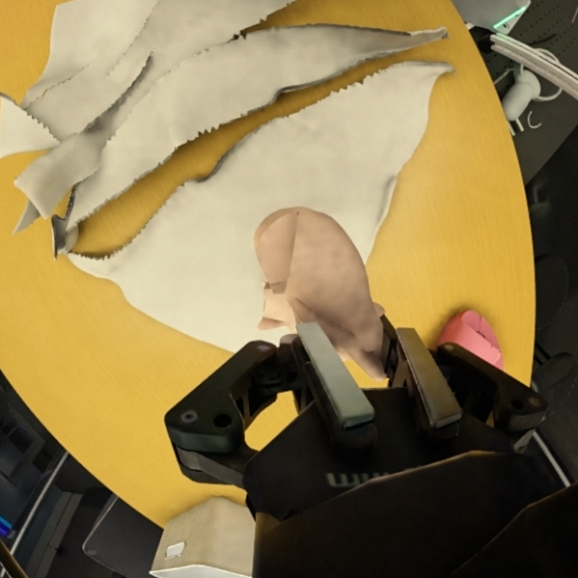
fingertip offset to the jagged off-white sheet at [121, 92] - left 20.1 centimetres; up 19.6 centimetres; forward 10.8 centimetres
